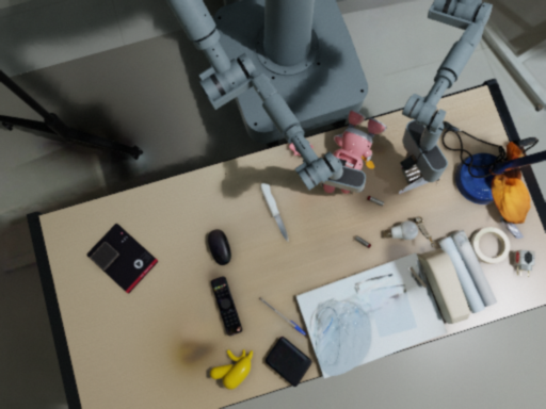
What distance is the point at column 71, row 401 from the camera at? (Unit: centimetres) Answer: approx. 147 centimetres
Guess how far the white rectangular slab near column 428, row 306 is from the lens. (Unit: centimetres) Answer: approx. 150 centimetres
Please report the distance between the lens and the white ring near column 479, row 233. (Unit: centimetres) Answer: approx. 154 centimetres
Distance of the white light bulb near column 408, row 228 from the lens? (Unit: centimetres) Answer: approx. 151 centimetres
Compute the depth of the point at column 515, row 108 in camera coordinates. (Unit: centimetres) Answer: approx. 244 centimetres
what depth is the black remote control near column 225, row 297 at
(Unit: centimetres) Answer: approx. 151 centimetres
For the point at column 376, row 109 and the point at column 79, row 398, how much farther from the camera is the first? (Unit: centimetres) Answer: approx. 97 centimetres
